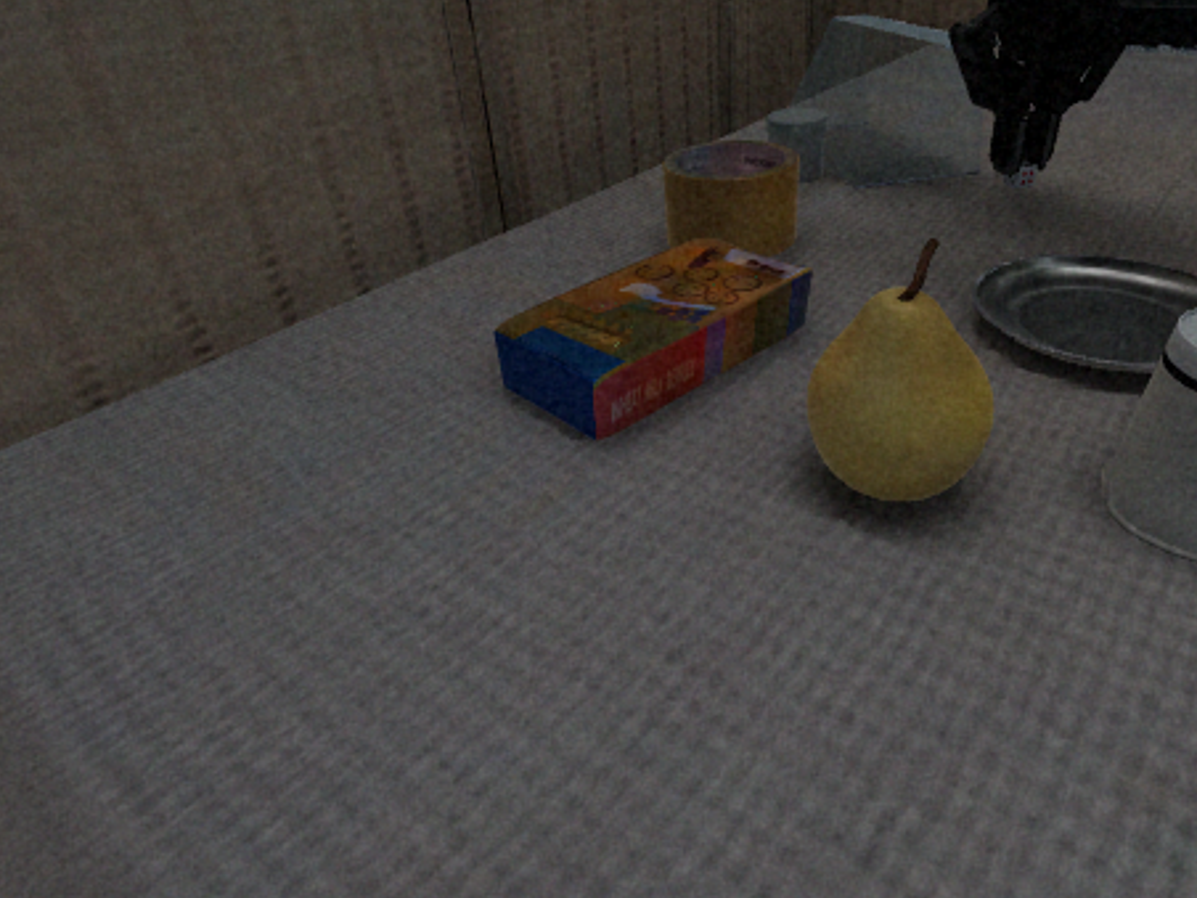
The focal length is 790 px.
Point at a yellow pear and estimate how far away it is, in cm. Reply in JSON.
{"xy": [888, 396], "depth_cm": 28.4}
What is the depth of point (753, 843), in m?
0.21
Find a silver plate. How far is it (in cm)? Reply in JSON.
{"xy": [1097, 292], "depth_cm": 46.6}
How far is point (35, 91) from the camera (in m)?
0.40
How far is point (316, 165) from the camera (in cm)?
55.0
